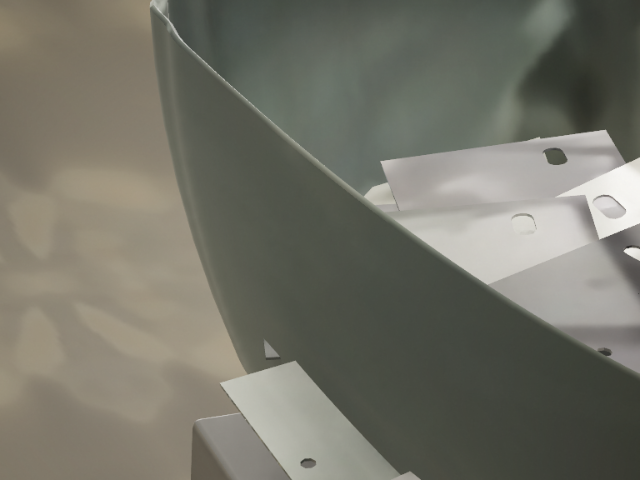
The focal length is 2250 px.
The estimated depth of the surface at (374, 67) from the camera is 74.6 centimeters.
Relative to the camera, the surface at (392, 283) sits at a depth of 53.0 centimeters.
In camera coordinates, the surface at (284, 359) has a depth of 61.1 centimeters.
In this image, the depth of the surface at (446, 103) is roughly 76.2 centimeters.
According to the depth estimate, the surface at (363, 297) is 54.4 centimeters from the camera.
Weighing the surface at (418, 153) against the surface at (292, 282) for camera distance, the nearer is the surface at (292, 282).
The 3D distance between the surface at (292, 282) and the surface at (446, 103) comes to 19.5 centimeters.
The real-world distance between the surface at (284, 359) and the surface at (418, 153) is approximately 16.3 centimeters.
